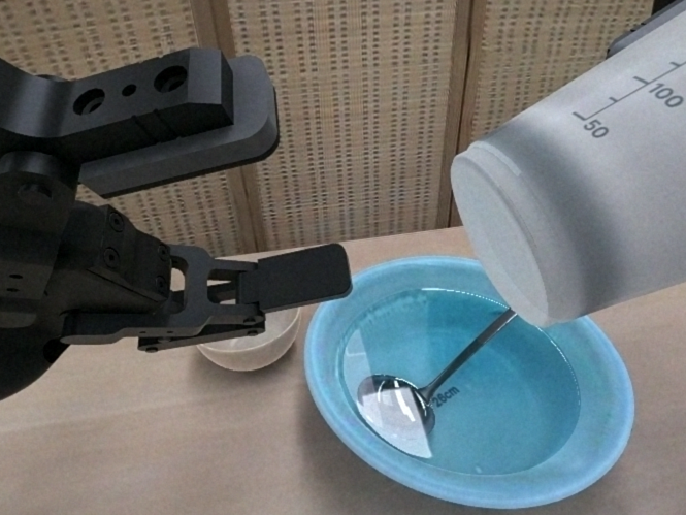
(1) camera to the surface at (88, 181) distance pls
(A) 2.0 cm
(B) 3.7 cm
(C) 7.0 cm
(D) 13.2 cm
Solution: (C)
(2) Taking 20 cm as the threshold, is the surface at (589, 347) beyond it from the camera?
(A) Yes
(B) No
Solution: (A)
(3) Please tell me the depth of the surface at (126, 118) as seen from the camera.
(A) 6.4 cm
(B) 4.4 cm
Solution: (A)
(4) What is the depth value of the surface at (225, 338)?
(A) 17.7 cm
(B) 36.0 cm
Solution: (A)
(5) Distance between the surface at (88, 181) and the surface at (126, 118) please
(A) 9.6 cm
(B) 1.6 cm
(C) 5.3 cm
(D) 2.9 cm
Solution: (B)
(6) How far does the surface at (405, 279) lie from the point of view of this shot?
(A) 42.8 cm
(B) 70.2 cm
(C) 115.1 cm
Solution: (A)
